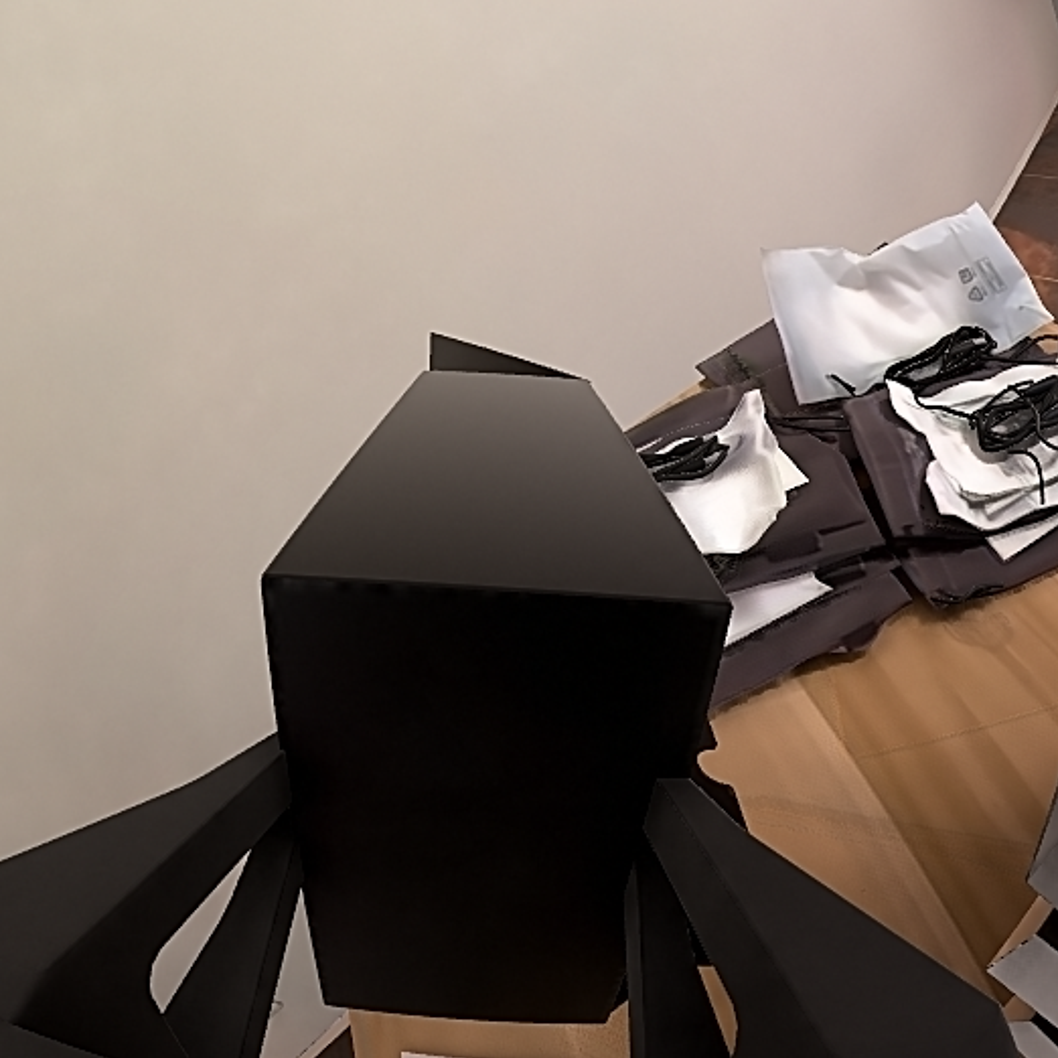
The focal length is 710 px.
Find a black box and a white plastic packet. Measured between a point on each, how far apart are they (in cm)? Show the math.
Black box: at (479, 550), depth ≈ 9.5 cm
White plastic packet: at (846, 311), depth ≈ 38.2 cm
Gap in the image plane ≈ 30.8 cm
Depth gap = 38.2 - 9.5 = 28.7 cm
Straight-line distance = √(gap in the image plane² + depth gap²) = √(30.8² + 28.7²) = 42.1 cm
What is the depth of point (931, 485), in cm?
29.6
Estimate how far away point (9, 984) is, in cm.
4.1
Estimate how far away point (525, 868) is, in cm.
10.6
